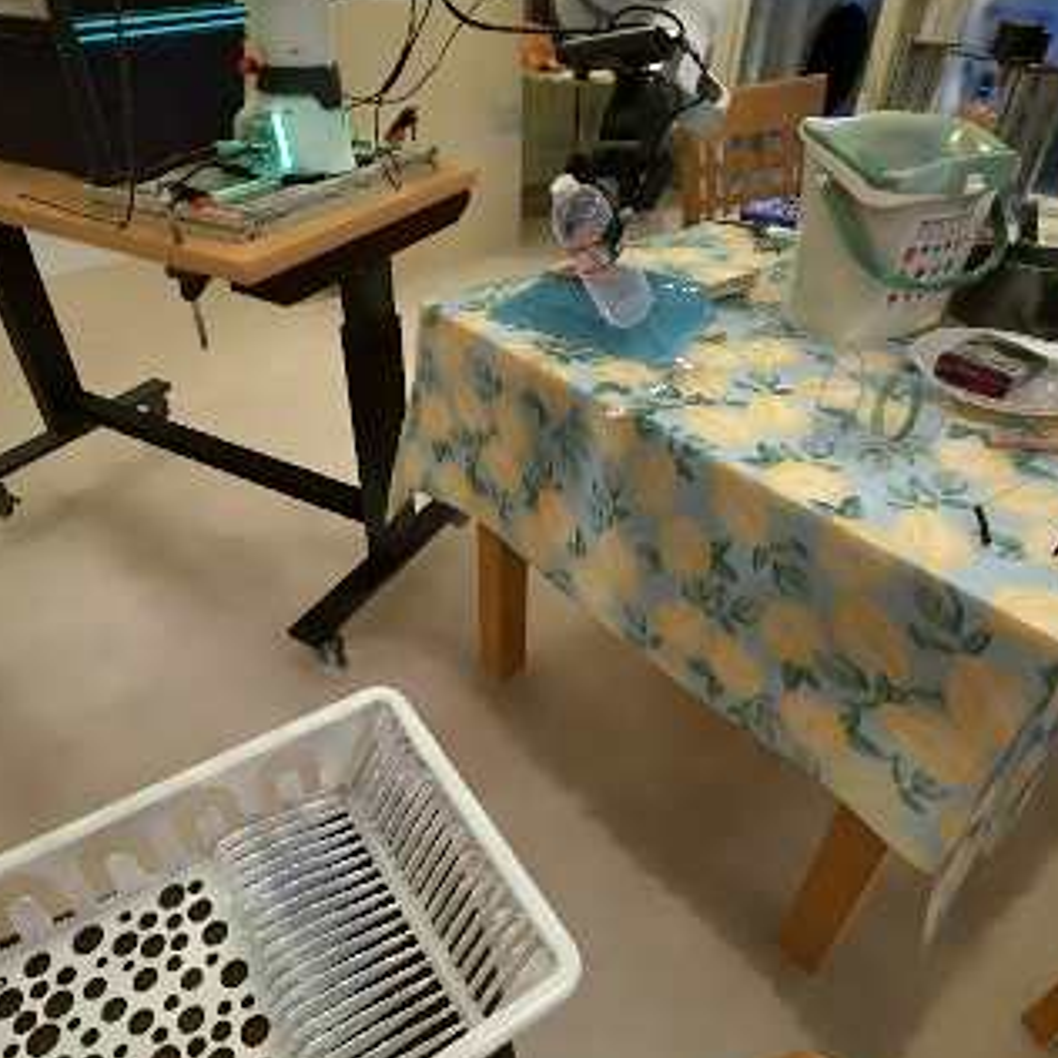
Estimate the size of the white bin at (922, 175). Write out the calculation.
Real size ≈ 27.8 cm
Edges: (797, 221), (1007, 241)
Size in the image = sqrt((1007 - 797)^2 + (241 - 221)^2) = 211 px
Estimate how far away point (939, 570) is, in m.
0.668
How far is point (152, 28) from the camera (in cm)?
122.9
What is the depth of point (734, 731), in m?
1.481
